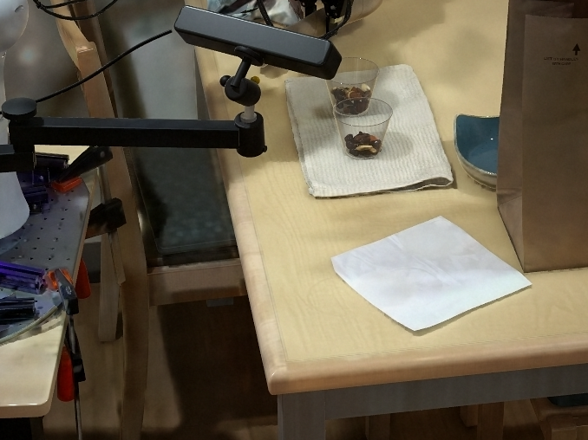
Input: Please report the distance between the lens and the white paper napkin @ <420, 289>.
Output: Roughly 7.7 ft.
Input: the depth at the clear plastic cup @ <360, 125>?
Output: I'd say 8.8 ft.
Input: What's the distance from my viewpoint to pixel <277, 356>?
Output: 7.3 ft.
Input: If I'm looking through this camera, how far away is pixel <82, 340>?
Output: About 11.7 ft from the camera.
Input: Need depth of pixel <360, 422> from the camera.
Output: It's 11.0 ft away.
Input: In this photo, does pixel <343, 375> lie less than 10 ft from the point the shot was taken from?
Output: Yes
Input: quick check: pixel <449, 85> or pixel <416, 346> closer to cam?
Output: Pixel <416, 346> is closest.
Input: How long would a straight line from the clear plastic cup @ <360, 125> to the white paper napkin @ <420, 289> be?
Output: Estimated: 1.3 ft.
